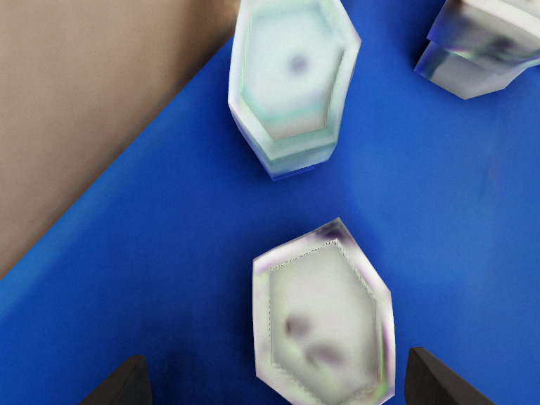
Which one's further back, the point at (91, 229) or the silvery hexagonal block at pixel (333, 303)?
the point at (91, 229)

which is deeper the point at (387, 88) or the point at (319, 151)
the point at (387, 88)

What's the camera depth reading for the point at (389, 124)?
approximately 18.0 centimeters

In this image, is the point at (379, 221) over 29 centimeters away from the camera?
no

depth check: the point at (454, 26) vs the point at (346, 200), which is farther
the point at (346, 200)

